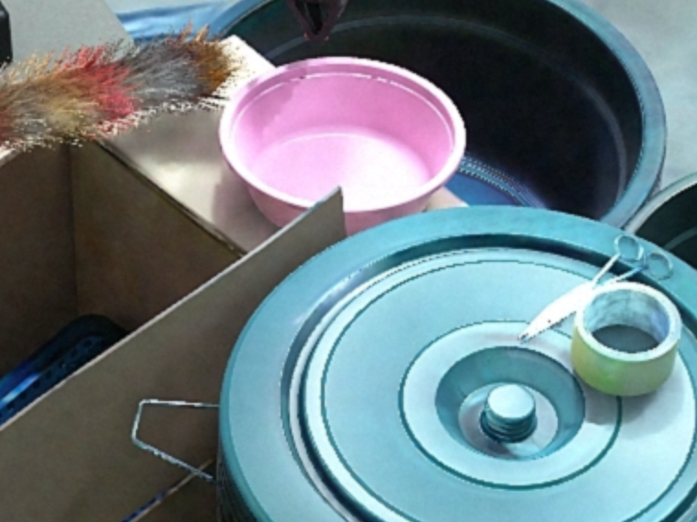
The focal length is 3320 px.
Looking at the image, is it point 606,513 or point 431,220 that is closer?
point 606,513

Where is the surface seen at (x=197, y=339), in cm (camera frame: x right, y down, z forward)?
(-13.8, 7.2, 302.9)

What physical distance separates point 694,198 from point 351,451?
66.0 centimetres

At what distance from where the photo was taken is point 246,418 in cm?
290.9

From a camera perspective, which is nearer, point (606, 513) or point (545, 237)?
point (606, 513)

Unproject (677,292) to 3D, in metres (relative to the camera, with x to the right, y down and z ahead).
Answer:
(0.300, 0.028, 3.032)

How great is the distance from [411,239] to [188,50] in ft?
1.445

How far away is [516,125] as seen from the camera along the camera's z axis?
3.731 meters

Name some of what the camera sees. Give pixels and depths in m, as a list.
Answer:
- pale yellow tape roll (626, 306): 2.980 m
- duster (48, 103): 3.313 m
- scissors (565, 303): 3.012 m
- teal dustbin lid (415, 354): 2.972 m

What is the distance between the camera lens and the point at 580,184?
3.658 meters

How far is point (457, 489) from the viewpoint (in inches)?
112.69

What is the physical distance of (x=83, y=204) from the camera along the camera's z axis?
354.6cm

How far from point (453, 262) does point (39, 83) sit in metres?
0.527

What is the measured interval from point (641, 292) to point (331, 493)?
34.0 centimetres

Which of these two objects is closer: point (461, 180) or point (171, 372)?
point (171, 372)

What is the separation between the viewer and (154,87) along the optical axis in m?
3.384

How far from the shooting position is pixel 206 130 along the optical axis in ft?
11.408

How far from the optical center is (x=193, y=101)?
3.422 m
